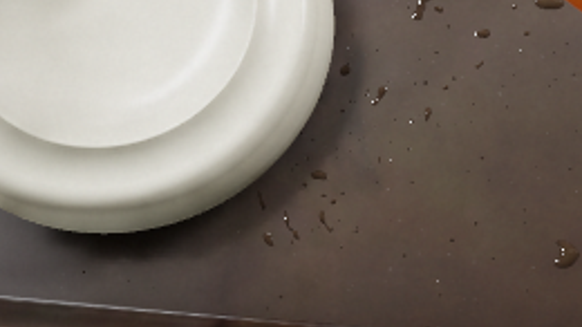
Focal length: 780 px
- The white plate at pixel (171, 57) — depth? Tell me briefly.
- Looks like 34.1 centimeters.
- How far back from the lens is point (567, 305)? Tell me briefly.
- Approximately 29.1 centimeters.
- Estimate the true distance between point (240, 281) and the white plate at pixel (171, 57). Tell me briefly.
- approx 9.7 centimeters
- For this image, determine the depth of point (240, 281). Answer in a sentence.
- I'd estimate 33.6 centimeters.
- How far is point (486, 25) from me, looking through this camera? Tell me briefly.
- Depth: 34.0 centimeters.
- how far point (3, 195) from point (502, 198)
Tell me briefly.
- roughly 20.0 centimeters
- Please tell me the depth of point (3, 195) as seen from the camera. Tell me briefly.
- Around 34.3 centimeters.
